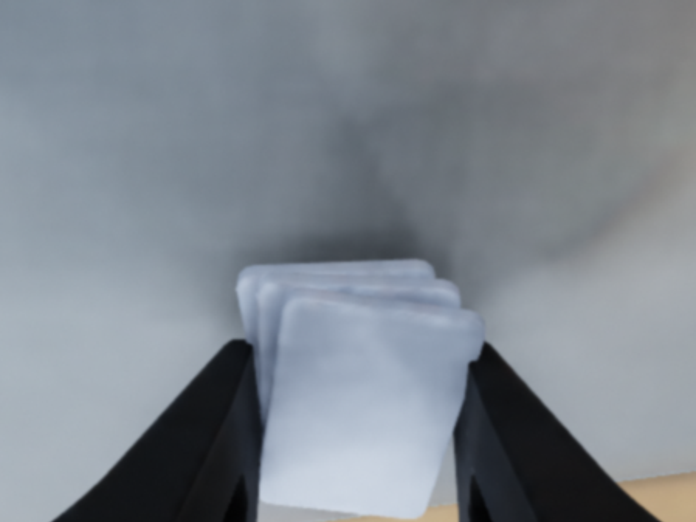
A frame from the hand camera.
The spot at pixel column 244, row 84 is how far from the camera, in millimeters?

Estimated at 87 mm.

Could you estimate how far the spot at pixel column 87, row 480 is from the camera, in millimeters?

Looks like 124 mm.

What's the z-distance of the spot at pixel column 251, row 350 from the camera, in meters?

Looks like 0.090 m.

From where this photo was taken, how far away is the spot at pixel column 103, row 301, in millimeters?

The depth is 104 mm.

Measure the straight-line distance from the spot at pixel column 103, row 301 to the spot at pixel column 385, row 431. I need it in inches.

Estimated: 1.6 in.

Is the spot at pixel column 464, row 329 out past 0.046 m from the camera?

Yes.

